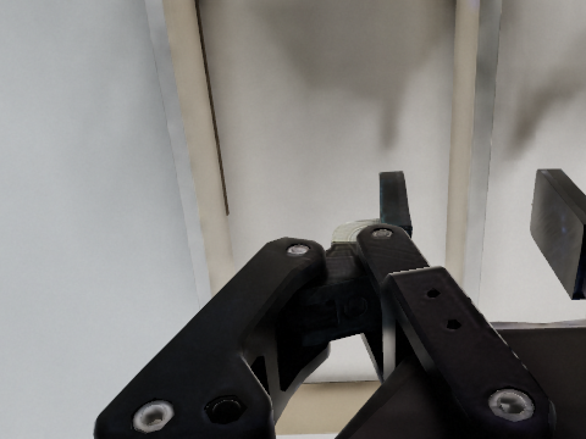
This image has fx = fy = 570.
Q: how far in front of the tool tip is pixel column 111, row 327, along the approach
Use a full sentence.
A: The forward offset of pixel column 111, row 327 from the gripper's fingertips along the approach axis is 35 mm.
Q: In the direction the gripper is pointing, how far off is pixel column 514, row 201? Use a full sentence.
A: In the gripper's forward direction, the gap from the tips to pixel column 514, row 201 measures 32 mm.
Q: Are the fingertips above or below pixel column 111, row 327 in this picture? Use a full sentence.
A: The fingertips appear above pixel column 111, row 327 in the picture.
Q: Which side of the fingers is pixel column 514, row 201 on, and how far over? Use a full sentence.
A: Relative to the jaws, the side-to-side position of pixel column 514, row 201 is 24 mm right.
